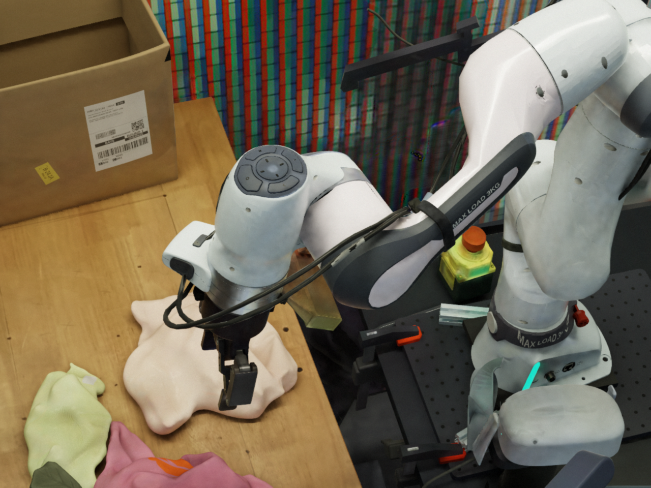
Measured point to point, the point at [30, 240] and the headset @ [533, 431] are 0.9 m apart.
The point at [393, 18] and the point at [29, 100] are 1.0 m apart.
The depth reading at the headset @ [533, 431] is 1.6 m.
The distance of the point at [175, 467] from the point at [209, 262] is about 0.5 m.
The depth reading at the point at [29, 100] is 1.8 m.
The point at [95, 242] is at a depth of 2.0 m.
